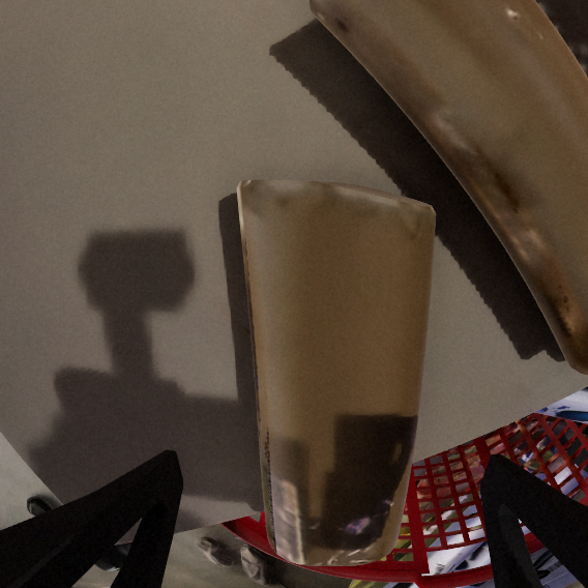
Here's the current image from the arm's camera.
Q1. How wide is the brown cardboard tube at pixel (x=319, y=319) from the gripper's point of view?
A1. The width of the brown cardboard tube at pixel (x=319, y=319) is 0.057 m.

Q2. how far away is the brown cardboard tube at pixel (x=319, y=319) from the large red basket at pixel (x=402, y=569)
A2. distance from the large red basket at pixel (x=402, y=569) to the brown cardboard tube at pixel (x=319, y=319) is roughly 0.395 m

